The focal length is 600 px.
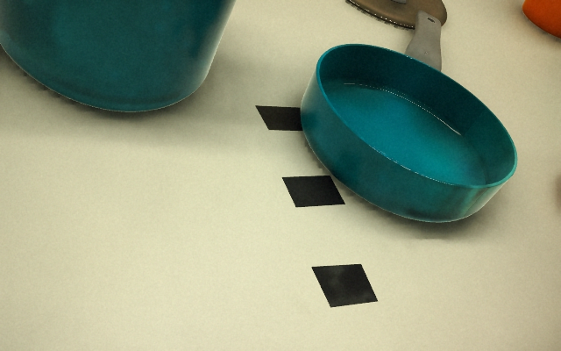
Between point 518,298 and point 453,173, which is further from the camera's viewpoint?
point 453,173

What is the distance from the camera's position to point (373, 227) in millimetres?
276

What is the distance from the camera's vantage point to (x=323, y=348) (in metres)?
0.220

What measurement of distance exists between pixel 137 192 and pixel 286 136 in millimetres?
89

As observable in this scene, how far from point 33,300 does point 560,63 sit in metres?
0.455

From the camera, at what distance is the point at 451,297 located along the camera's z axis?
26.2 cm

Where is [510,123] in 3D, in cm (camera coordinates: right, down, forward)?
(15.1, -3.4, 39.4)

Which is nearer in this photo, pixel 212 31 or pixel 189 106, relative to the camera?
pixel 212 31

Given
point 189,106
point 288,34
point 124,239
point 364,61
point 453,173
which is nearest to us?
point 124,239

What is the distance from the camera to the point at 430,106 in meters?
0.362

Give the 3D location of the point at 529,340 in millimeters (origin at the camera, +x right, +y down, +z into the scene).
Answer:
(108, 71, 261)

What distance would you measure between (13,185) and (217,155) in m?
0.088

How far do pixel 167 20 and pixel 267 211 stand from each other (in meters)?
0.089

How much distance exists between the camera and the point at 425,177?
26.5cm

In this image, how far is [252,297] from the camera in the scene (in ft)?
0.739

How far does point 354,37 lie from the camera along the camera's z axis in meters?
0.401

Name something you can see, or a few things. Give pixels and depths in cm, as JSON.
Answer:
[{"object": "teal frying pan", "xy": [358, 131], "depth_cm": 32.1}]

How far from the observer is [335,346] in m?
0.223
